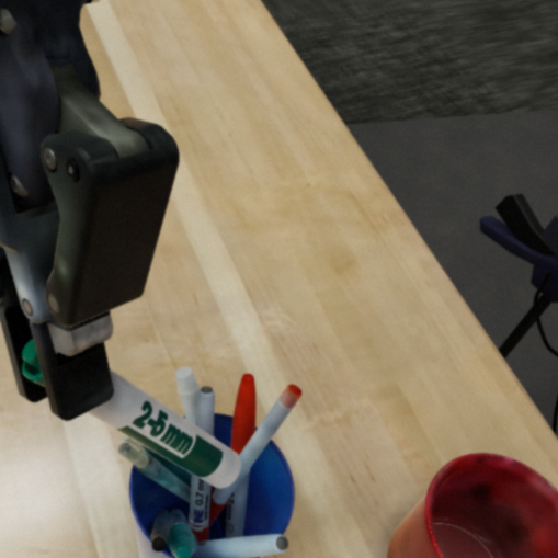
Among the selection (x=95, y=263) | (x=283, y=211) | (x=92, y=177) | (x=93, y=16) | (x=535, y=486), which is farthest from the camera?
(x=93, y=16)

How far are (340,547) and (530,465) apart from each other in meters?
0.158

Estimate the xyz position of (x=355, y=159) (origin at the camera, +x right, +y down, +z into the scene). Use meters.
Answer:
(0.073, -0.113, 0.684)

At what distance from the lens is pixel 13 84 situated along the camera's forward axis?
178 mm

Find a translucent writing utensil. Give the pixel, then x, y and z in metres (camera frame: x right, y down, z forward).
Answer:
[138,459], at (-0.066, 0.084, 0.322)

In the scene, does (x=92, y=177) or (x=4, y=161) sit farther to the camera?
(x=4, y=161)

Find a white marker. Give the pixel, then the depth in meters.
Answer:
[164, 441], 0.273 meters

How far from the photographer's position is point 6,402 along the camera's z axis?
443 mm

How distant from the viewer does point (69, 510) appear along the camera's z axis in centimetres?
40.6

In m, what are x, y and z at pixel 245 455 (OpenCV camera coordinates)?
(-0.017, 0.087, 0.342)

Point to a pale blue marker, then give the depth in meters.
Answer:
(232,545), 0.314 meters

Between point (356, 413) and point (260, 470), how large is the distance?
133 mm

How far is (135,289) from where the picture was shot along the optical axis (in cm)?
20.7

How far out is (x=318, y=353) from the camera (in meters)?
0.522

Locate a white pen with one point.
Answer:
(289,396)

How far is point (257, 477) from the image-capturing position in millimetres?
383

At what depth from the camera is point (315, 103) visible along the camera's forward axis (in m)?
0.731

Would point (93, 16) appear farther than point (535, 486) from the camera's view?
Yes

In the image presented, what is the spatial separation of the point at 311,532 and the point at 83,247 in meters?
0.309

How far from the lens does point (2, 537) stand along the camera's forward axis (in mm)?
388

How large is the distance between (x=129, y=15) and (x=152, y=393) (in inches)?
18.55
